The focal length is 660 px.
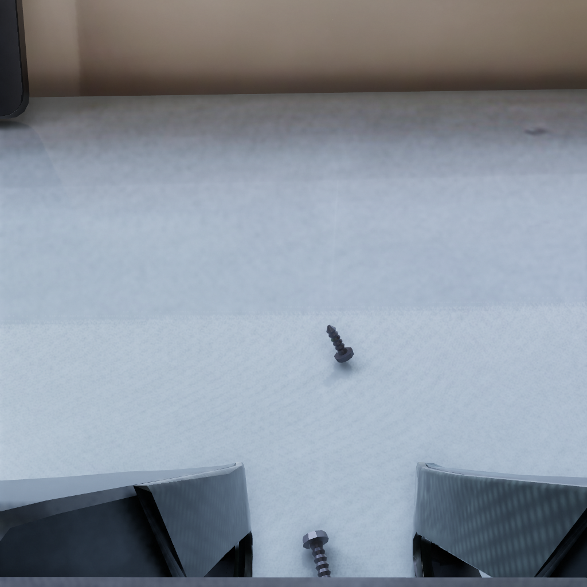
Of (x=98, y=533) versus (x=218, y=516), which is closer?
(x=98, y=533)

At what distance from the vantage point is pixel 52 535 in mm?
30

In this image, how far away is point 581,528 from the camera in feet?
0.148

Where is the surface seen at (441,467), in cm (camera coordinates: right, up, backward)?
(2.2, -2.6, -9.7)

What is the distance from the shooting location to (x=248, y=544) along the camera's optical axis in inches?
3.57

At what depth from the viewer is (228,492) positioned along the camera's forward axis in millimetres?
72

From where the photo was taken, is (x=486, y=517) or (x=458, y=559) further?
(x=458, y=559)

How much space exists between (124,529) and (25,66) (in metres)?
0.253

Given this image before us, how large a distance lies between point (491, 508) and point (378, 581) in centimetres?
4.4

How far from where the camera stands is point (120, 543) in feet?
0.130

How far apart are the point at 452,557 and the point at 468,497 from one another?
27 millimetres

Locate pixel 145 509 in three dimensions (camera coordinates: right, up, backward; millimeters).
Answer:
(-10, -14, -44)

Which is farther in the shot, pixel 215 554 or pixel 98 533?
pixel 215 554

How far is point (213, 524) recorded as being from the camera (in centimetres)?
6.3

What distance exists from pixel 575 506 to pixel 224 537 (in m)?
0.038

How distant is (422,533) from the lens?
0.085m

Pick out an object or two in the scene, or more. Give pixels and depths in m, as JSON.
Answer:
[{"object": "small metal screw", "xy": [321, 566], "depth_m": 0.107}]

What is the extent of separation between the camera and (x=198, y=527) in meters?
0.056
